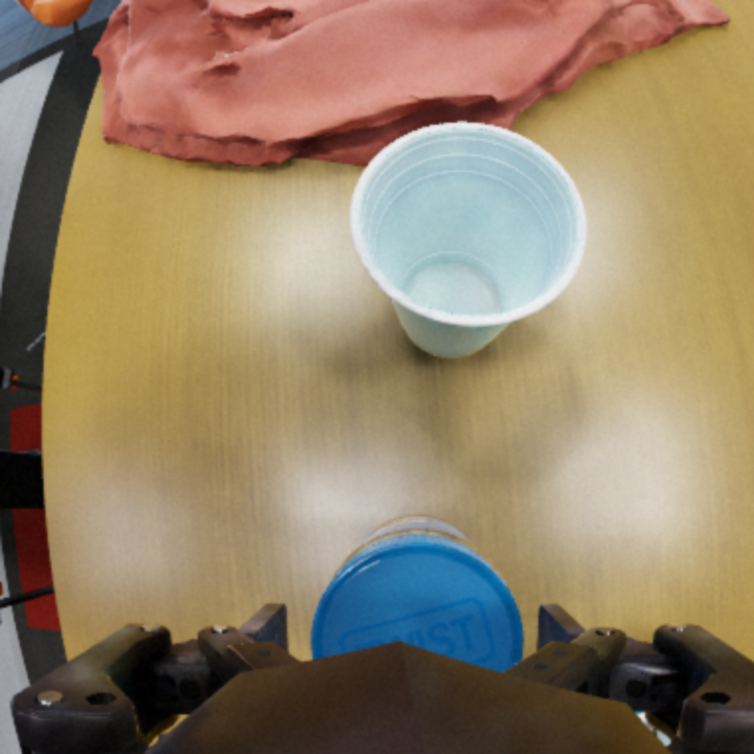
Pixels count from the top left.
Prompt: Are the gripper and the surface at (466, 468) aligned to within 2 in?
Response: No.

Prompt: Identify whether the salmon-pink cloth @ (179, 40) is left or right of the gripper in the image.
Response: Left.

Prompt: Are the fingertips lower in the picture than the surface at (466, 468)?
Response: Yes.

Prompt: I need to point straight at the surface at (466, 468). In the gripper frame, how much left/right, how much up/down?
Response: Right by 1.2 in, then up by 2.4 in.

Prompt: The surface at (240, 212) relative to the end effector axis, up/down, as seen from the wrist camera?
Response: Up by 9.2 in.

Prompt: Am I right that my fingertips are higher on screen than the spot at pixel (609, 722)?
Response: Yes.

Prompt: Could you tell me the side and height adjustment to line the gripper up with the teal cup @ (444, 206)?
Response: Right by 0.6 in, then up by 7.6 in.

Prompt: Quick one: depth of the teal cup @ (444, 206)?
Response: 9.5 in.

